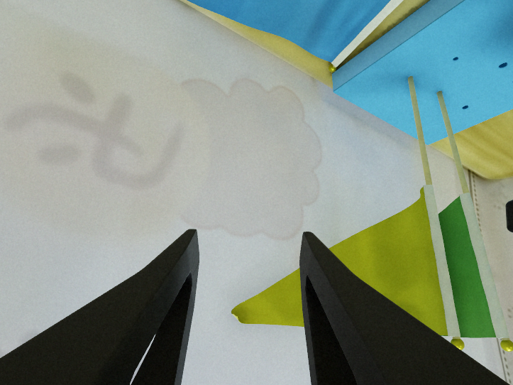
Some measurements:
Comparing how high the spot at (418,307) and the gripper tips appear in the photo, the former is lower.
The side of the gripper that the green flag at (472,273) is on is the right.
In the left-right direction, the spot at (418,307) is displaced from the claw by 13.7 cm right.
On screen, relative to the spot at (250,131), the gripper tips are lower.
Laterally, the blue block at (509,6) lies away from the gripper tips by 21.8 cm right.
